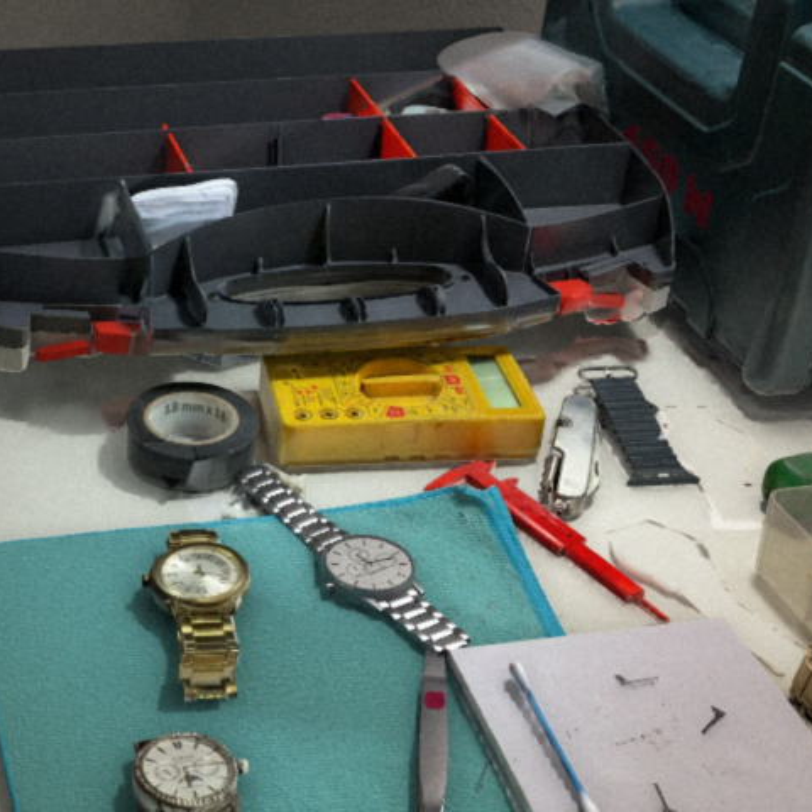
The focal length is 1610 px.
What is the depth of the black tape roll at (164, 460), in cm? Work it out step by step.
Actual size ≈ 6.0 cm
Edge pixels: (125, 438), (258, 438)
Size in the image = 258 - 125 = 133 px
Depth = focal length · actual size / size in the image = 1610 · 6.0 / 133 = 72.6 cm
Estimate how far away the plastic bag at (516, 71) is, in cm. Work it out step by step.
Actual size ≈ 9.9 cm
Edge pixels: (438, 65), (603, 79)
Size in the image = √((603 - 438)² + (79 - 65)²) = 166 px
Depth = focal length · actual size / size in the image = 1610 · 9.9 / 166 = 96.0 cm
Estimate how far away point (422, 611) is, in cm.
64.2
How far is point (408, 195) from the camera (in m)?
0.808
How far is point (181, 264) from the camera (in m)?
0.765
